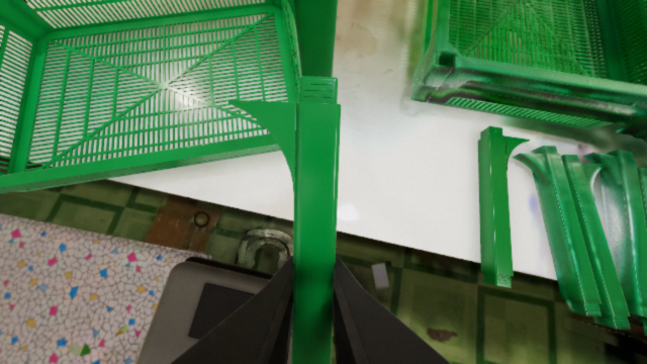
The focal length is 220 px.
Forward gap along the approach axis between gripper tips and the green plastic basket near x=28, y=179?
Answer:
In the pointing direction, the distance still to close between the jaws and the green plastic basket near x=28, y=179 is 10.0 cm.
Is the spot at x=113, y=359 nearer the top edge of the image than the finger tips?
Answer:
No.
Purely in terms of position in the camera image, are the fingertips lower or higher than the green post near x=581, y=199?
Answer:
The fingertips are lower in the camera image.
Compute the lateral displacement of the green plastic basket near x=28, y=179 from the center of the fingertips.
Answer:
For the fingers to line up with the green plastic basket near x=28, y=179, the hand should shift 25.3 cm to the left.
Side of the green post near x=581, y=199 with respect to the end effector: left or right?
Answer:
Relative to my fingers, the green post near x=581, y=199 is on my right.
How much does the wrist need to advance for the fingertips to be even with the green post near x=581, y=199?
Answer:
Looking down the gripper's axis, the fingertips are behind the green post near x=581, y=199 by 11.3 cm.
